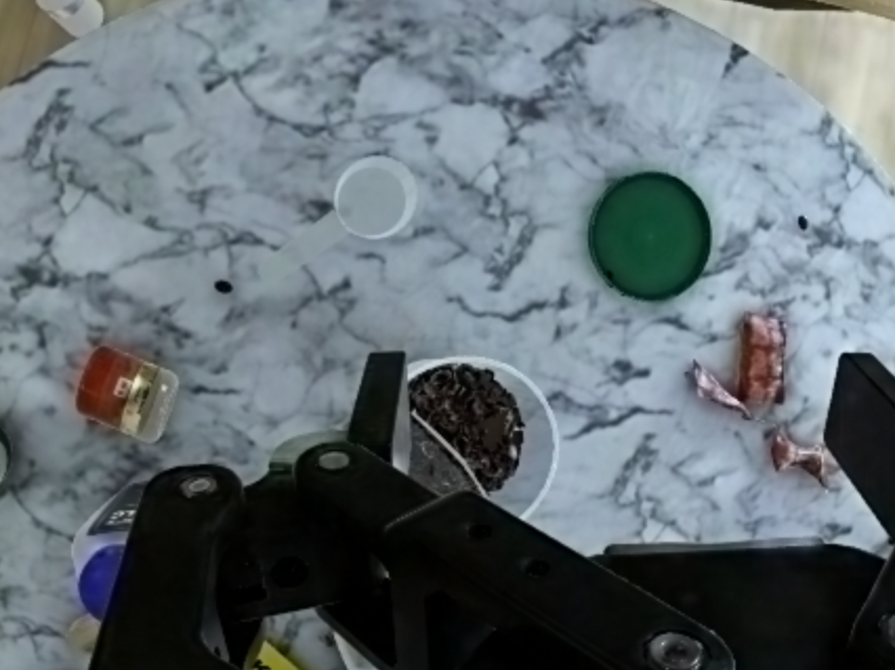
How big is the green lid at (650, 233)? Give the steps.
Physical span ≈ 8.8 cm
Edges: (650, 170), (650, 302)
Span in pixels = 302 - 170 = 132 px
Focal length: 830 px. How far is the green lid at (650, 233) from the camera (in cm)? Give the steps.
Distance = focal length × physical span / span in pixels = 830 × 8.8 / 132 = 55.3 cm
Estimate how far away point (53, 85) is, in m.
0.438
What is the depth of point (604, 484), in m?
0.560
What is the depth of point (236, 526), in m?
0.105
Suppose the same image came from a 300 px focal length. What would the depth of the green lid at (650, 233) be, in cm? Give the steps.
Distance = focal length × physical span / span in pixels = 300 × 8.8 / 132 = 20.0 cm
